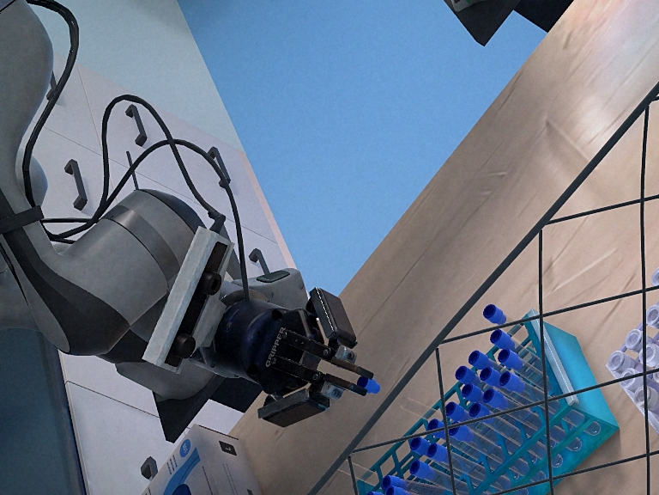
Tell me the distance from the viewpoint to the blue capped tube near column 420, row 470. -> 1.24 meters
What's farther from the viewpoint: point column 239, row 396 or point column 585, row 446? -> point column 239, row 396
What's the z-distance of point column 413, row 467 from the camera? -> 1.25 meters
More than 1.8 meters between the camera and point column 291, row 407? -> no
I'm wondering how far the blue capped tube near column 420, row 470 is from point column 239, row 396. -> 0.67 meters
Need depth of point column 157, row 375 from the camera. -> 1.78 meters
